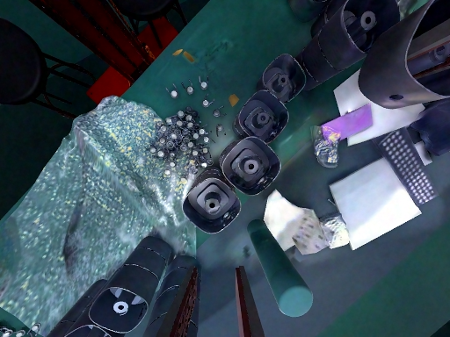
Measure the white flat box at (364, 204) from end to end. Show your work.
Real size ≈ 19.5 cm
Edges: (342, 216), (402, 184)
Size in the image = sqrt((402 - 342)^2 + (216 - 184)^2) = 68 px
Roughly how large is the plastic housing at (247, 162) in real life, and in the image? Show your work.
Real size ≈ 8.7 cm
Edges: (231, 146), (269, 184)
Size in the image = sqrt((269 - 231)^2 + (184 - 146)^2) = 54 px
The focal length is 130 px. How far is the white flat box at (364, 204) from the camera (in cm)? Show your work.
Depth = focal length * real size / size in the image = 130 * 19.5 / 68 = 37.3 cm
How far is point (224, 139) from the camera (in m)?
0.321
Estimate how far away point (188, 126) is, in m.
0.297
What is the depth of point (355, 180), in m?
0.368
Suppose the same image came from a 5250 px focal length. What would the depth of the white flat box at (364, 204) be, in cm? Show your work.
Depth = focal length * real size / size in the image = 5250 * 19.5 / 68 = 1505.5 cm
